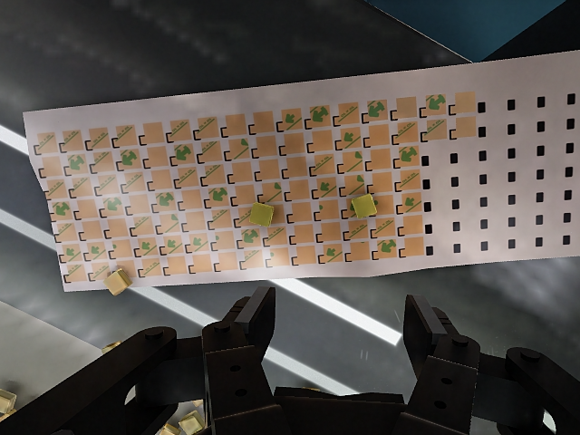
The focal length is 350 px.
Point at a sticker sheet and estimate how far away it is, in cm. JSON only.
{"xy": [505, 178], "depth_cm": 18.2}
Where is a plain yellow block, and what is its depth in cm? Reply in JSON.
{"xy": [361, 202], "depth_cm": 18.2}
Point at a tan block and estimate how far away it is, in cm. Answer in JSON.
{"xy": [191, 426], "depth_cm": 21.1}
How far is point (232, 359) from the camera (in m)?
0.09
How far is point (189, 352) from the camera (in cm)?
10.5
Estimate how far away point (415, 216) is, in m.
0.19
